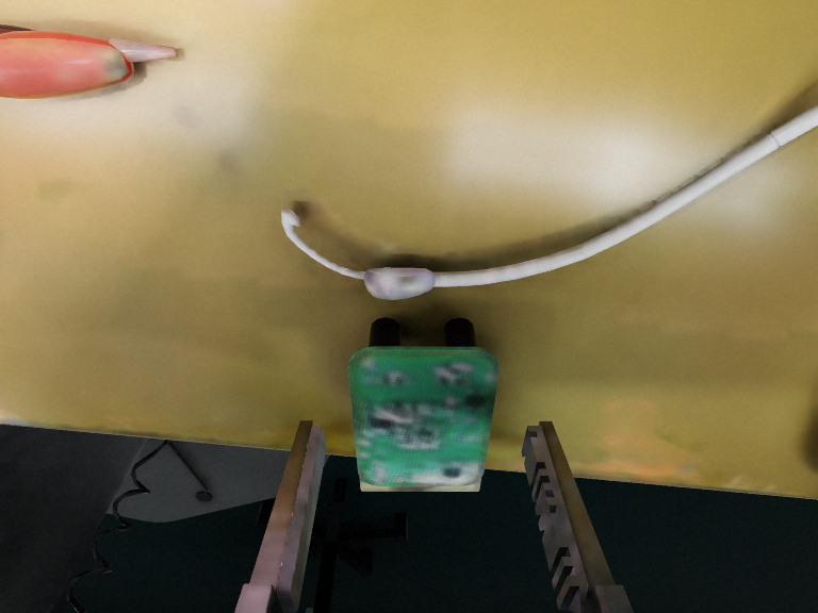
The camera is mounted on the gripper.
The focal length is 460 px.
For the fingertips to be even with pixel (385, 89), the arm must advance 2.7 cm.
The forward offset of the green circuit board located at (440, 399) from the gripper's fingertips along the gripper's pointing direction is 0.6 cm.
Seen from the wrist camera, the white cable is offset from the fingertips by 1.4 cm to the left.
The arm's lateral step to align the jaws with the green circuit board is 0.4 cm to the right.
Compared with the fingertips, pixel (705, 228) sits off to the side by 7.6 cm to the right.
